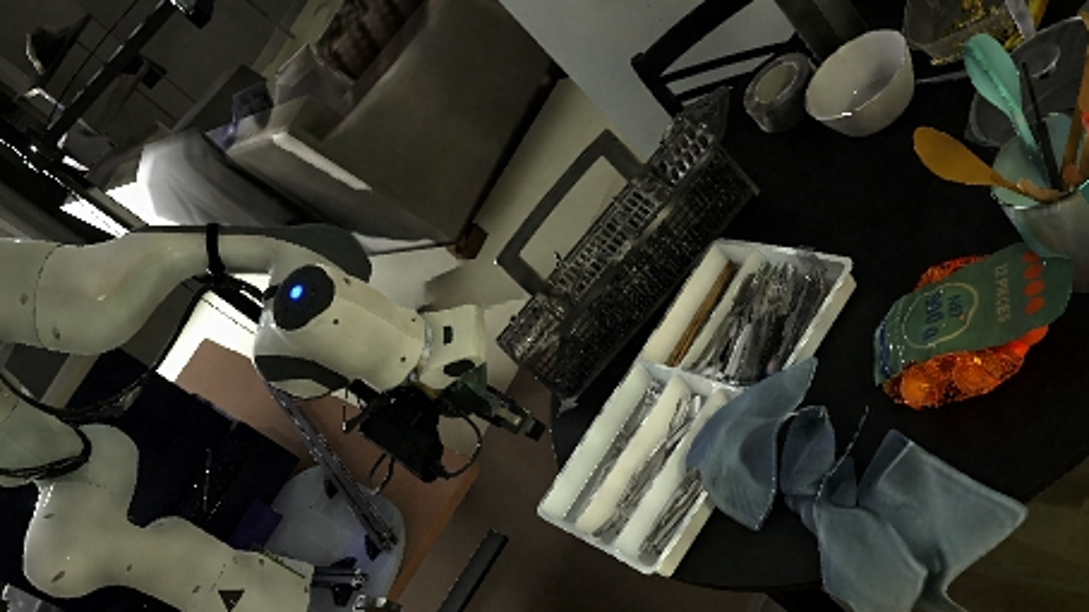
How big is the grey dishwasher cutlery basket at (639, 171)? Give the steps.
Physical size ≈ 46.4 cm
Edges: (509, 357), (705, 132)
Size in the image = √((705 - 509)² + (357 - 132)²) = 298 px
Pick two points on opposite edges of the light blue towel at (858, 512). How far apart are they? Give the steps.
Physical size ≈ 19.0 cm
Edges: (821, 566), (911, 439)
Size in the image = √((911 - 821)² + (566 - 439)²) = 156 px
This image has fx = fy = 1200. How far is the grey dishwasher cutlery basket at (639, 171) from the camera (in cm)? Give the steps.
Depth = focal length × physical size / size in the image = 1200 × 46.4 / 298 = 186.8 cm
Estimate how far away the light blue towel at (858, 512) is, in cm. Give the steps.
Depth = focal length × physical size / size in the image = 1200 × 19.0 / 156 = 146.2 cm
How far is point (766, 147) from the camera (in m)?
1.929
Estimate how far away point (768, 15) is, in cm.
223.8
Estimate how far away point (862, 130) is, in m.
1.739
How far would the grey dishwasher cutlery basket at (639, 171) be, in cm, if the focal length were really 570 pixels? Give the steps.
Depth = focal length × physical size / size in the image = 570 × 46.4 / 298 = 88.8 cm
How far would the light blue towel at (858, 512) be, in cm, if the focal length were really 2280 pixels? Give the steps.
Depth = focal length × physical size / size in the image = 2280 × 19.0 / 156 = 277.7 cm
